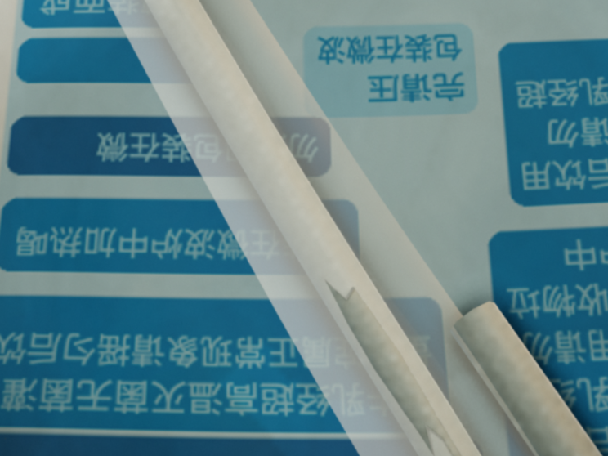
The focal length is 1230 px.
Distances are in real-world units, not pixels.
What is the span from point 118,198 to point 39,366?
0.014 metres

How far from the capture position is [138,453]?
89 millimetres

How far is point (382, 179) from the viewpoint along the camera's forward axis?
0.097 m

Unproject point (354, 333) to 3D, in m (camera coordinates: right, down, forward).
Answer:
(0.004, 0.008, 0.089)

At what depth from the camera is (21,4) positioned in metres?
0.100

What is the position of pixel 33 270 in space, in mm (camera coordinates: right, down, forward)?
(-21, 3, 93)

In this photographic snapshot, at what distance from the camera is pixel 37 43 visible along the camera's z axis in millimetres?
99

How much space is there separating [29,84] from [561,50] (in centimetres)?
4.3

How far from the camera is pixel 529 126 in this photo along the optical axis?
0.320ft

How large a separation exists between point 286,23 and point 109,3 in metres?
0.015

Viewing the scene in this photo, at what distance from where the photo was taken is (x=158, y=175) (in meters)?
0.096

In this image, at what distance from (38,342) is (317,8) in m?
0.035

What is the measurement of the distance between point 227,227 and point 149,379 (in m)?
0.013

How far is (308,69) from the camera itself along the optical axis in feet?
0.326

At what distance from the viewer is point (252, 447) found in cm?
8.9

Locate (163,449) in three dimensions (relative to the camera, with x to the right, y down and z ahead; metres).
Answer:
(-0.010, 0.016, 0.089)

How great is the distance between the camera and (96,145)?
0.096m
